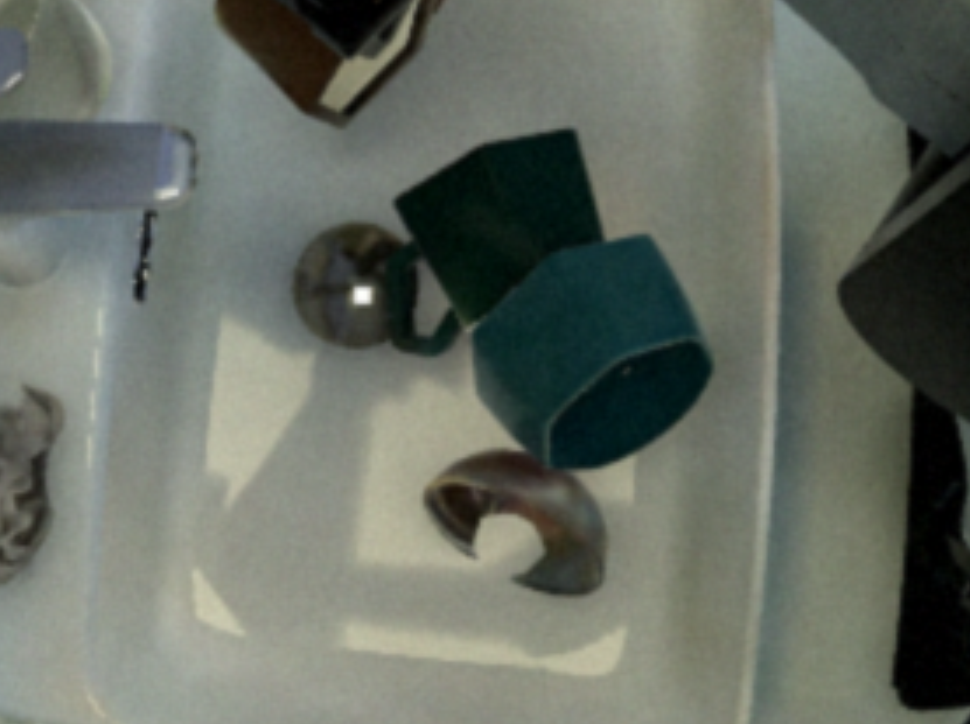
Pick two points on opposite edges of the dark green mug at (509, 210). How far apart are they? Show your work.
Actual size ≈ 12.0 cm
Edges: (389, 297), (584, 158)
Size in the image = √((584 - 389)² + (297 - 158)²) = 239 px
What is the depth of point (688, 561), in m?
0.45
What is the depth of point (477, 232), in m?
0.43
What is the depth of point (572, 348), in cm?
39.0
